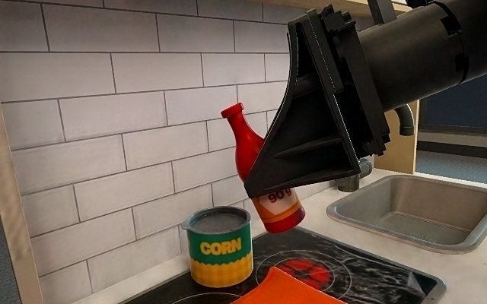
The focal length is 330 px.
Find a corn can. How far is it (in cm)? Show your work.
Position in the image: (217, 264)
Edges: (189, 258), (252, 252)
Span in pixels = √((252 - 189)² + (258 - 252)²) = 63 px
Actual span ≈ 6.0 cm
Distance from the camera = focal length × actual span / span in pixels = 330 × 6.0 / 63 = 31.4 cm
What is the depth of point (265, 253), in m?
0.355
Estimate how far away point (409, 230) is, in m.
0.524
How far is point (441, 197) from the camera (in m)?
0.539
